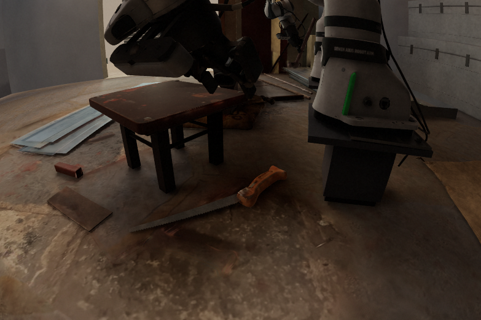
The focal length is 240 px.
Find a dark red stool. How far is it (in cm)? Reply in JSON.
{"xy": [144, 114], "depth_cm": 40.1}
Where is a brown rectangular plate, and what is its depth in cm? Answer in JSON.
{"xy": [64, 200], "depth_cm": 45.8}
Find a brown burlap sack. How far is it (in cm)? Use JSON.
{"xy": [466, 187], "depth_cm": 40.4}
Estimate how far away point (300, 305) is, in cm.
25.4
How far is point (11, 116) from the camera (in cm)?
126.8
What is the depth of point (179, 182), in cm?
55.0
